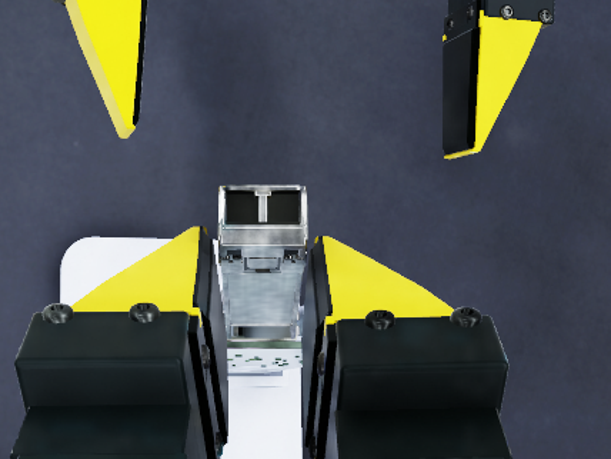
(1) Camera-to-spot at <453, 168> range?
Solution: 407 mm.
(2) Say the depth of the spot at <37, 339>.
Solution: 140 mm.
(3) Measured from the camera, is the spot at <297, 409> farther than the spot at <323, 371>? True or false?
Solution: True.
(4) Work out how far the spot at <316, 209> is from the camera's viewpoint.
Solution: 391 mm.
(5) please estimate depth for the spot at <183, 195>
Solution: 379 mm.
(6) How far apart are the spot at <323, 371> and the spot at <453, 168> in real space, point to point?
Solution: 268 mm.
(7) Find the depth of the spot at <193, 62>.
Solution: 387 mm.
